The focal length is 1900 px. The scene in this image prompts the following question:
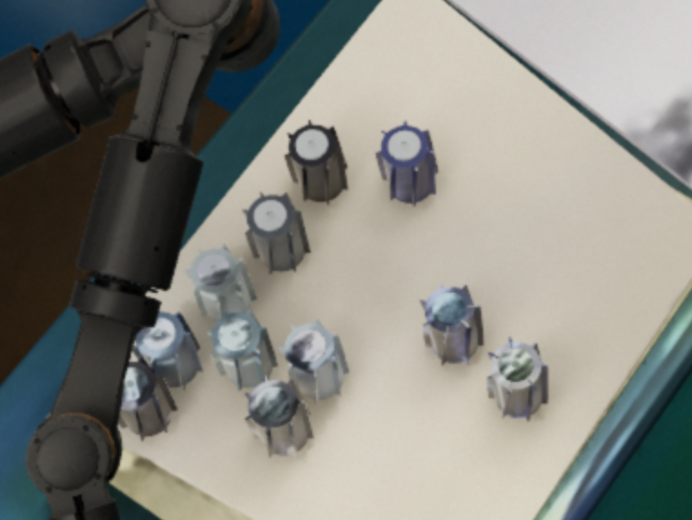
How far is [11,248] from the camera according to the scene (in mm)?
2013

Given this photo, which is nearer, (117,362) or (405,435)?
(117,362)

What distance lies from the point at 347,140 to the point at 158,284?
48.4 cm

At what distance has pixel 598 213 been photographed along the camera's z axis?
63.23 inches

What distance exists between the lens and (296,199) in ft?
5.40

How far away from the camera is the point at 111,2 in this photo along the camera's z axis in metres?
2.67

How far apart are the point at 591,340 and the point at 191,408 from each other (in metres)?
0.33

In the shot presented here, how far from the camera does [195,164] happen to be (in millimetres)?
1214

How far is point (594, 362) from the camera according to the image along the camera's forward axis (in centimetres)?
155.1

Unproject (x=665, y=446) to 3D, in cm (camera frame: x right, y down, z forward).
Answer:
(26.0, 15.1, 154.0)

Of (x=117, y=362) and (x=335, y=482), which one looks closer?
(x=117, y=362)

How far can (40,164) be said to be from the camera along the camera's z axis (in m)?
2.05

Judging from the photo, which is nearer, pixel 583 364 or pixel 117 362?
pixel 117 362

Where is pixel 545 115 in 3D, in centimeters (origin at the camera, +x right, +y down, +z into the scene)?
(17.4, -12.6, 165.1)

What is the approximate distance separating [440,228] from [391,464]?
8.37 inches

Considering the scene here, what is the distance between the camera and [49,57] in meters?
1.28

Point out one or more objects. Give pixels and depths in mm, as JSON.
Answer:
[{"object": "finned cylinder", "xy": [454, 317], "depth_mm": 1505}]

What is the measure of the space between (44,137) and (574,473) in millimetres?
522
